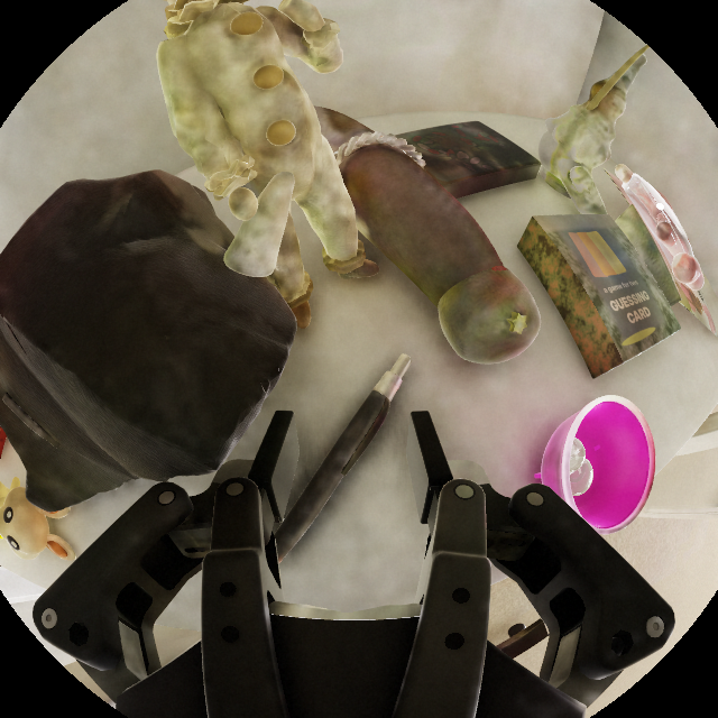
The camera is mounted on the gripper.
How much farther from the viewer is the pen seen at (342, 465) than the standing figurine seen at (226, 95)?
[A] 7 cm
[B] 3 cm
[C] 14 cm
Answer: A
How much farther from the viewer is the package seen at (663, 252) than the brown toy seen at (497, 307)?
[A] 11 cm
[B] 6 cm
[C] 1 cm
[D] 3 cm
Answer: D
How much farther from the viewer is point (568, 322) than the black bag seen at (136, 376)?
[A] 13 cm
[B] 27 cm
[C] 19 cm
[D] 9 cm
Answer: D
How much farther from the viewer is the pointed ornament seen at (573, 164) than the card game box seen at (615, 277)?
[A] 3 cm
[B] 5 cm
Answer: A
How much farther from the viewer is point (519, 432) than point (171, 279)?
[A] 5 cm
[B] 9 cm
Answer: A
